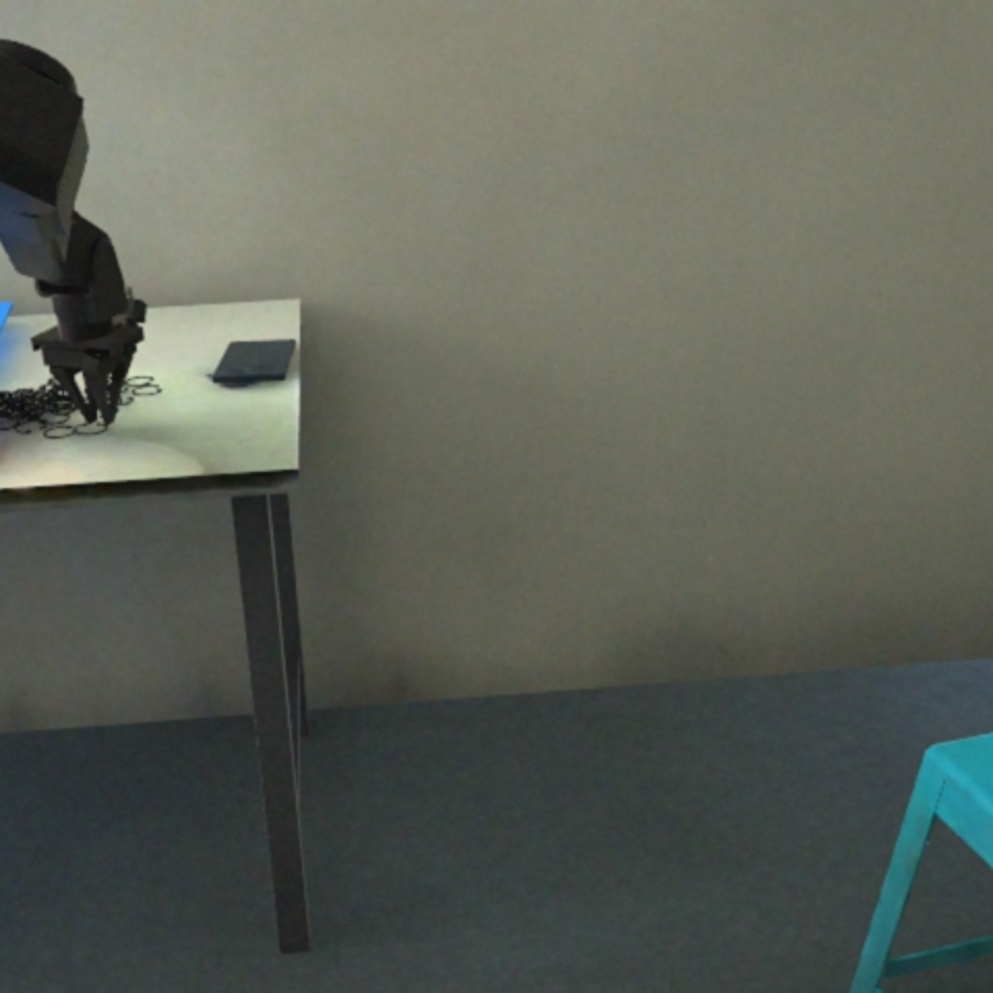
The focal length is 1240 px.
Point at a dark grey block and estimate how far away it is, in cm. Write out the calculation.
Location: (241, 358)
Edge pixels: (219, 360), (291, 360)
Apparent size = 291 - 219 = 72 px
Physical size: about 9.1 cm
Distance from the camera = focal length * physical size / apparent size = 1240 * 9.1 / 72 = 156.7 cm
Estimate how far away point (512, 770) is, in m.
1.970
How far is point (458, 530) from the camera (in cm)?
204.2
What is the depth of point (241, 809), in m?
1.910
